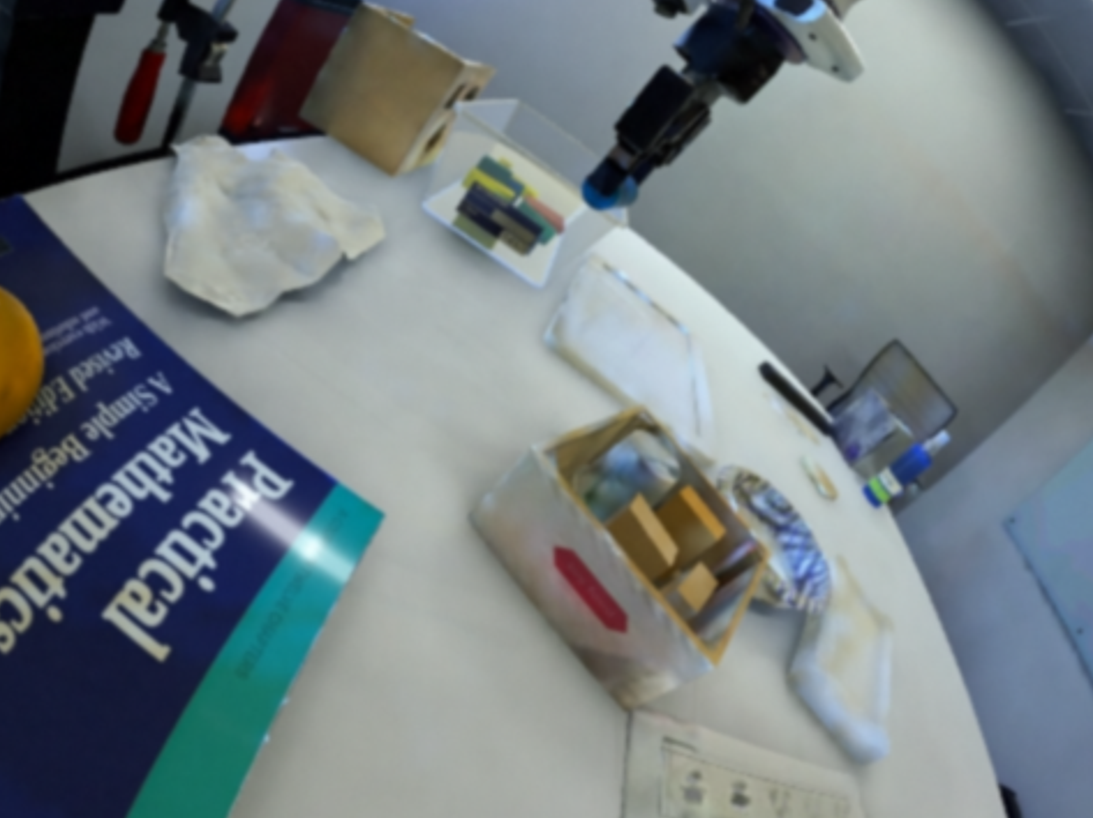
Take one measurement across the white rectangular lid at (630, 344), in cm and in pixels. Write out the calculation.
Physical span ≈ 20.6 cm
Endpoints: (566, 295), (711, 406)
Span in the image = √((711 − 566)² + (406 − 295)²) = 183 px
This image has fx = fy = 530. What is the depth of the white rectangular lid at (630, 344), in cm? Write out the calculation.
Distance = focal length × physical span / span in the image = 530 × 20.6 / 183 = 59.7 cm
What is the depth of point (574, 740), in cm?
21.3
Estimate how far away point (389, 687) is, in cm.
17.9
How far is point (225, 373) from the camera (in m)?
0.220
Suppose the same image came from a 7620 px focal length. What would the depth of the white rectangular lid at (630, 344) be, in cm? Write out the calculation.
Distance = focal length × physical span / span in the image = 7620 × 20.6 / 183 = 857.8 cm
